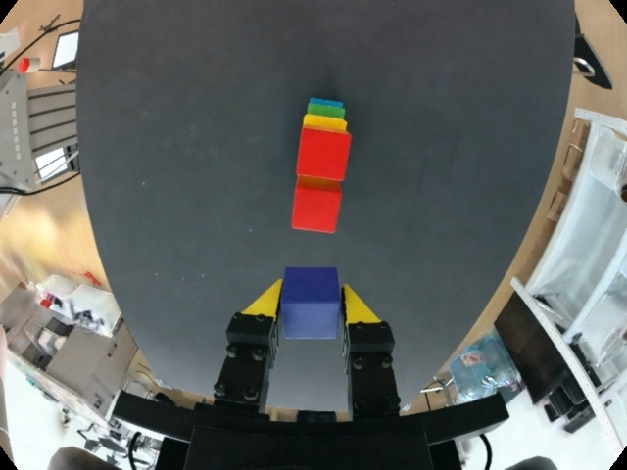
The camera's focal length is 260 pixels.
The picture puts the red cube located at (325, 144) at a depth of 15.0 cm.
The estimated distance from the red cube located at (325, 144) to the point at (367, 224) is 17.6 cm.
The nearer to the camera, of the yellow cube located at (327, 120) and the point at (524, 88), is the yellow cube located at (327, 120).
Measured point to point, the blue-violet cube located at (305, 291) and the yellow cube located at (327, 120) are 11.6 cm apart.
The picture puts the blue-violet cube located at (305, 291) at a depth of 13.1 cm.
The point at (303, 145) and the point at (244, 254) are 21.5 cm apart.
